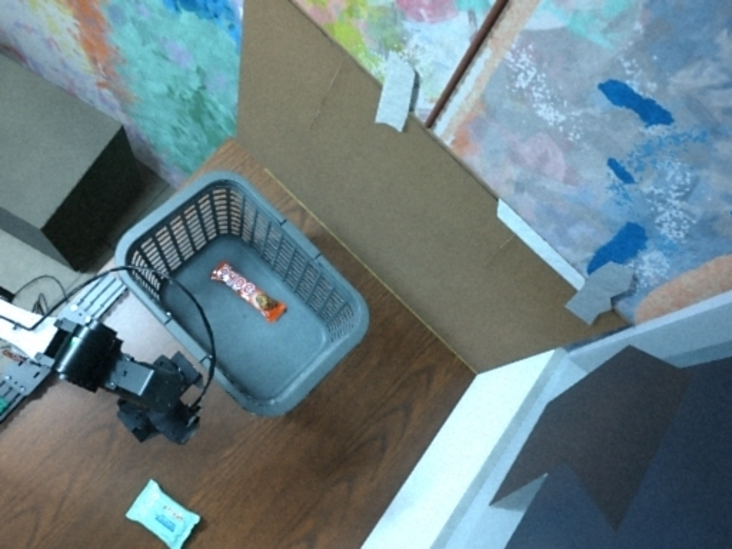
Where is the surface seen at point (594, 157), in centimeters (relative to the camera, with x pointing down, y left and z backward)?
(-13.9, -27.3, -79.1)

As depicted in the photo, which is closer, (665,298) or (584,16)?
(584,16)

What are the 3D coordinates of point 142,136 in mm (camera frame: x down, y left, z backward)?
(-433, 702, -2076)

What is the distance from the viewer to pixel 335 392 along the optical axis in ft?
4.844

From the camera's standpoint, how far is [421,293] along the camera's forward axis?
1.449 m

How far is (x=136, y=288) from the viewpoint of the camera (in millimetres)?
1187

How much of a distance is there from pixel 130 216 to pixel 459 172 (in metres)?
1.558

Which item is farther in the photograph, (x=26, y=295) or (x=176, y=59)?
(x=26, y=295)

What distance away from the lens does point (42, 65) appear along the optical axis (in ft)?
7.008

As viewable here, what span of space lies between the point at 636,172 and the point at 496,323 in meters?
0.575

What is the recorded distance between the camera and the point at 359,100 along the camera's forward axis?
42.30 inches

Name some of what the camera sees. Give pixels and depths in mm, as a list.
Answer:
- red snack bar wrapper (260, 303): 1455 mm
- grey plastic basket (292, 342): 1463 mm
- light blue packet (165, 522): 1318 mm

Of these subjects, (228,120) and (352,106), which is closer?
(352,106)

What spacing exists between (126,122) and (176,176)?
0.231 meters

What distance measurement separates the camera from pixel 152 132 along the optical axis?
1.981 metres

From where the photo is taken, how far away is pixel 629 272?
0.884 m

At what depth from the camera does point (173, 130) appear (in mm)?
1853

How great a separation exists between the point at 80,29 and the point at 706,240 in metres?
1.564
